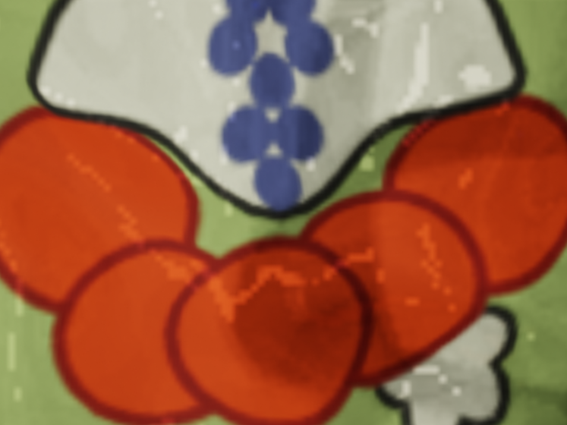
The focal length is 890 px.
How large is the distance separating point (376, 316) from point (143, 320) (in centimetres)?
2.4

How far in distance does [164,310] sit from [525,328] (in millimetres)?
38

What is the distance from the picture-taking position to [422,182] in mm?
93

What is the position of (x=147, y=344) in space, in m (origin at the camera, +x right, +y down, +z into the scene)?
(-0.014, 0.014, 0.092)

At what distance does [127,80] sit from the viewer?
92mm

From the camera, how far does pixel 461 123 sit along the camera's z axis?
0.09 metres

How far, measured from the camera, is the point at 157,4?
0.308 feet

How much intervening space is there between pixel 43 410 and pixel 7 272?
0.048 feet

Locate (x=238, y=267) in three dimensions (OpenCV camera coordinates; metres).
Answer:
(-0.005, 0.006, 0.092)

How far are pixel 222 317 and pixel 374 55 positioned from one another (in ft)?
0.10

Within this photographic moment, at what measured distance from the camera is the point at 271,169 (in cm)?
9.3

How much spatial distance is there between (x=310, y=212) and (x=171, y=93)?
0.02m

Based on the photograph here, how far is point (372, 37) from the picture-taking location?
0.09 metres

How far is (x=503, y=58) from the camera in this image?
94 millimetres

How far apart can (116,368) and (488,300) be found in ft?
0.13

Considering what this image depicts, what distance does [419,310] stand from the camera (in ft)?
0.30

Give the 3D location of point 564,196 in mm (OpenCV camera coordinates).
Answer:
(30, -2, 96)

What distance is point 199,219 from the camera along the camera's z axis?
0.09m
